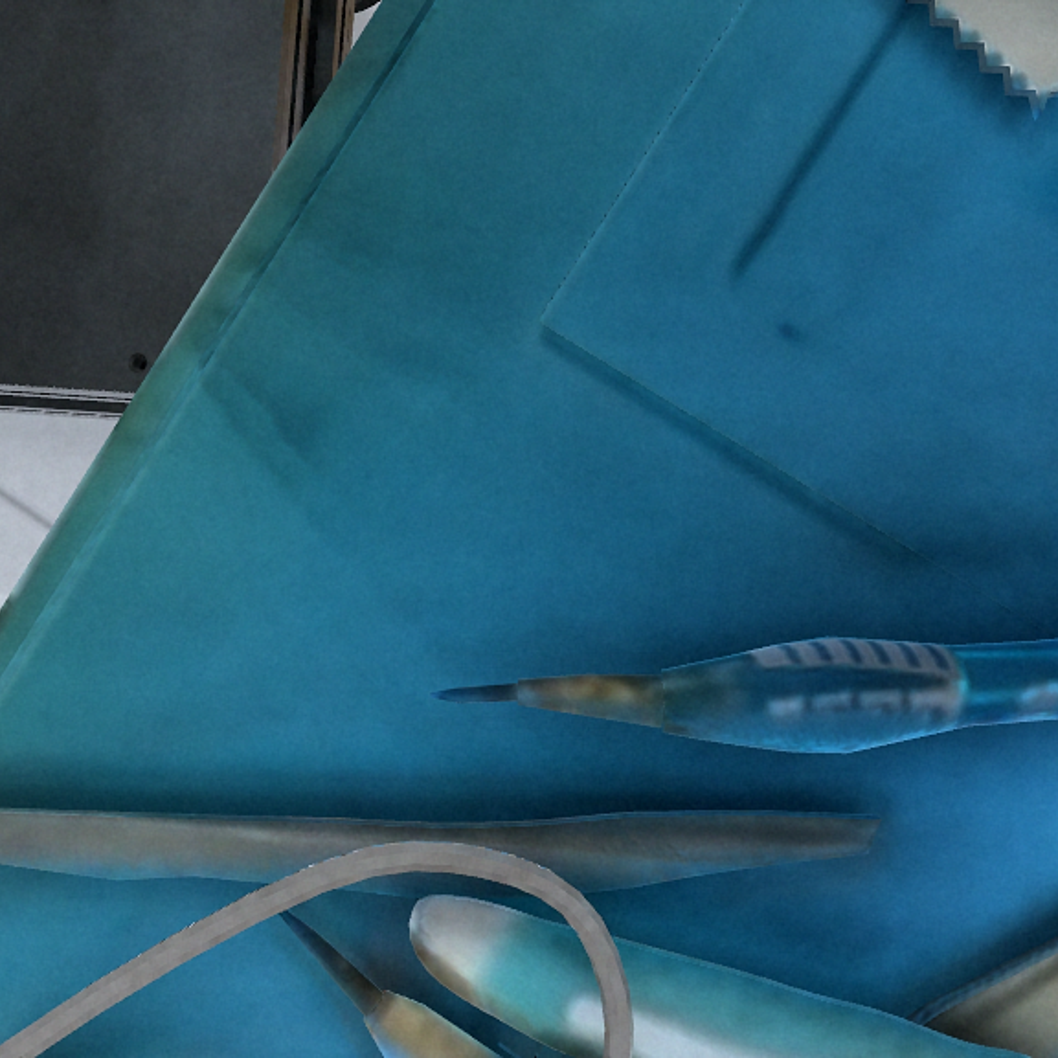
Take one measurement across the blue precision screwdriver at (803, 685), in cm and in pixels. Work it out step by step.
True size ~ 1.3 cm
Edges: (802, 641), (806, 753)
Apparent size = sqrt((806 - 802)**2 + (753 - 641)**2) = 112 px
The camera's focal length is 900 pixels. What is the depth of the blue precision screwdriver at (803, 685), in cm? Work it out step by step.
Depth = focal length * true size / apparent size = 900 * 1.3 / 112 = 10.4 cm
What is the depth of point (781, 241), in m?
0.12
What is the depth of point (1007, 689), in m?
0.10
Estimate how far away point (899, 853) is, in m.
0.11
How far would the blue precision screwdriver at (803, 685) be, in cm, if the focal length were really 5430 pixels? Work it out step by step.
Depth = focal length * true size / apparent size = 5430 * 1.3 / 112 = 63.0 cm
